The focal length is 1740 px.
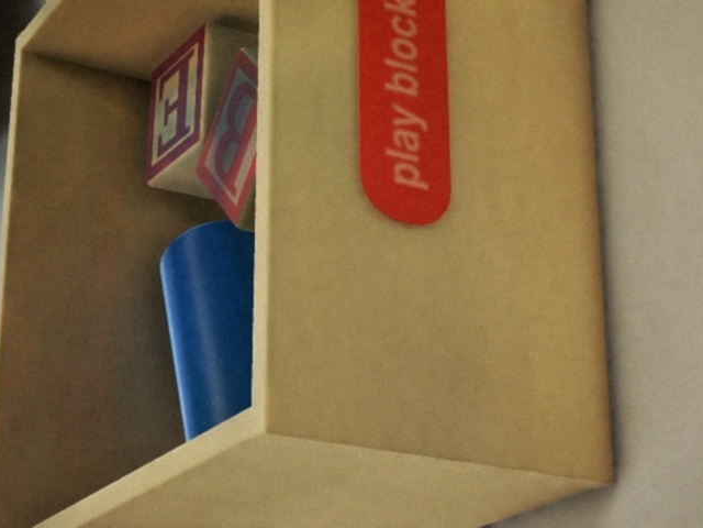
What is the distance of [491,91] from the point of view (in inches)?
11.68

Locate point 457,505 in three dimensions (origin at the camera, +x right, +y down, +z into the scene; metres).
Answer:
(0.018, 0.041, 0.299)

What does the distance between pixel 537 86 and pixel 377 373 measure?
0.066 meters

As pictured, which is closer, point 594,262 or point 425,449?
point 425,449

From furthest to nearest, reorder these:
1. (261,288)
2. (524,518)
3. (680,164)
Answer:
1. (524,518)
2. (680,164)
3. (261,288)

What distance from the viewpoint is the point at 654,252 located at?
286mm

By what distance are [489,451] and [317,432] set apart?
0.100 ft

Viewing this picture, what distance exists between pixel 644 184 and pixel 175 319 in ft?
0.407

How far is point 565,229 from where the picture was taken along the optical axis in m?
0.295

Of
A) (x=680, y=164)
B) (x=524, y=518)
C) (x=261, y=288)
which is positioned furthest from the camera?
(x=524, y=518)

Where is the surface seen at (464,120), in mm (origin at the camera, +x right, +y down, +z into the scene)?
(19, -24, 292)

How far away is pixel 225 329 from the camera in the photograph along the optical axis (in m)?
0.365

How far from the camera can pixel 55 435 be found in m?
0.376

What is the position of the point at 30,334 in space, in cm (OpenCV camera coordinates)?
(-7.0, 1.5, 38.0)

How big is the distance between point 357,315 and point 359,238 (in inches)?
0.51

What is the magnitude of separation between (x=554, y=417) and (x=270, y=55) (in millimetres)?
74

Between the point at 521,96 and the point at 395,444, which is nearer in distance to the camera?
the point at 395,444

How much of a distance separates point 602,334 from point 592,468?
2.4 centimetres

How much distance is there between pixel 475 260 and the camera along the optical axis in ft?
0.930

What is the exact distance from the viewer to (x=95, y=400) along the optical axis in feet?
1.257

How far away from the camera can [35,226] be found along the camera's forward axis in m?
0.389

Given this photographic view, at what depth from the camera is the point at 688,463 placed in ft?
0.882
